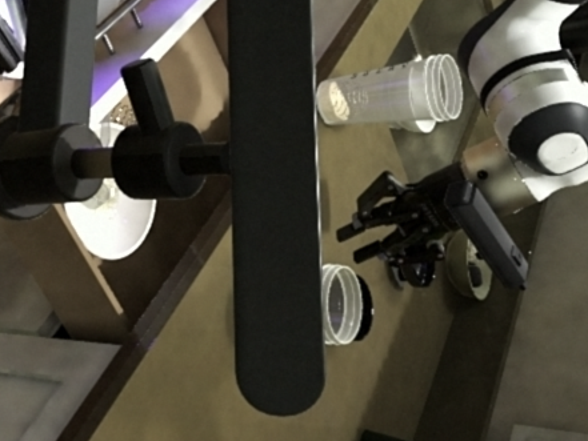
Q: Check which of the spot at pixel (180, 156) and the tall clear plastic cup near (412, 95) is farther from the camera. Reply in plain English.
A: The tall clear plastic cup near (412, 95) is further.
Q: Depth of the spot at pixel (263, 243) from the viewer? Roughly is fine. Reply in plain English.
A: Looks like 11 in.
Q: Give the depth of the spot at pixel (412, 289) relative to the camera. Roughly is fine. Reply in plain English.
A: Looks like 59 in.
